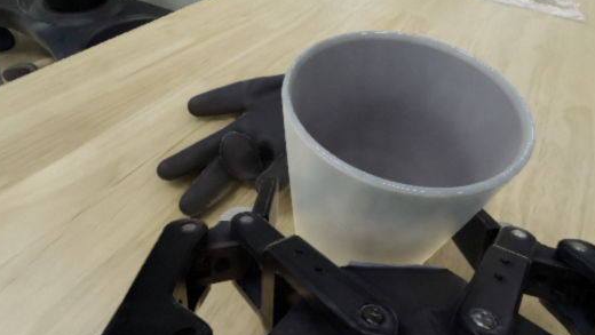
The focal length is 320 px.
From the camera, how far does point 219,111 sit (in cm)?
27.0

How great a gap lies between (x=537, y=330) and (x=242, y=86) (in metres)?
0.251

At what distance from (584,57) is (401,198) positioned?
17.76 inches

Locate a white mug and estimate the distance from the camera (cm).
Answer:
(409, 128), 15.9 cm

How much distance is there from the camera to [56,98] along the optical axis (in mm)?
289

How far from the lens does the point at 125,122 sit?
27.2 cm

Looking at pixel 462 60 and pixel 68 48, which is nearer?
pixel 462 60

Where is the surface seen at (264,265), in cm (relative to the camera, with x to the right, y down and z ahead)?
(-0.9, 2.9, 9.7)

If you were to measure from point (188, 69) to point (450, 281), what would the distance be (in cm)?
30.6

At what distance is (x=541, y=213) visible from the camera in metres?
0.222

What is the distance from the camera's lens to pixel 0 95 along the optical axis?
0.950 ft

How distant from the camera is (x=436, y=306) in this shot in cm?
8.2

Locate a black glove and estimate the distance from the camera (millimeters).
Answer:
(235, 145), 223 millimeters

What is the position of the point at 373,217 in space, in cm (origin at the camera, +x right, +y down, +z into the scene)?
(2.3, 1.5, 9.4)

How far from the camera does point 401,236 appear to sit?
100 millimetres

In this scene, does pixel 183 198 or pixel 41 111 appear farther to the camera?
pixel 41 111

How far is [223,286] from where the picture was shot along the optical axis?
19.1 cm

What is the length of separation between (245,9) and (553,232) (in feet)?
1.315

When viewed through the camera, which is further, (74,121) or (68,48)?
(68,48)
